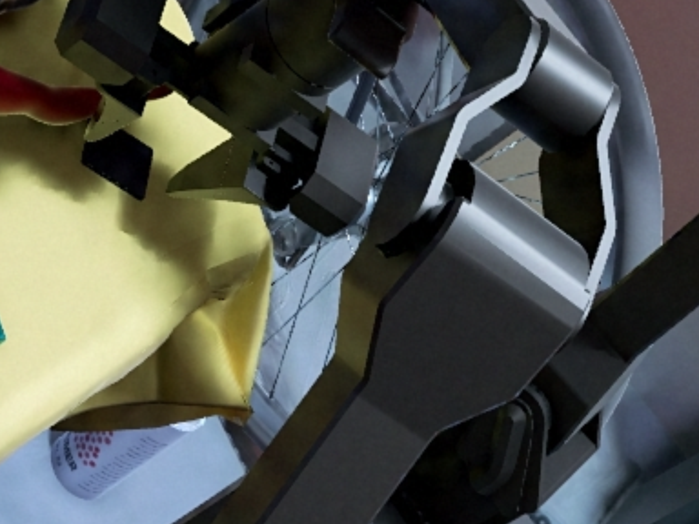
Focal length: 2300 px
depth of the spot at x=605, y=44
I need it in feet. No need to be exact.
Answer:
6
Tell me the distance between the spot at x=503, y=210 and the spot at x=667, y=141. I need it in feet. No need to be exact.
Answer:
6
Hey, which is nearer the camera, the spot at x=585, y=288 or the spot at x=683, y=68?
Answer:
spot at x=585, y=288
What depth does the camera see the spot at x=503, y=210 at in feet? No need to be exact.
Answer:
3
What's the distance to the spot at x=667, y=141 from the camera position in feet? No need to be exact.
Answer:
9
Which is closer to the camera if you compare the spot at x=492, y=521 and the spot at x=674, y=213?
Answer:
spot at x=492, y=521
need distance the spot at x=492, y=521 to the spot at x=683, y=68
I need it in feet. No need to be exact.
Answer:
5
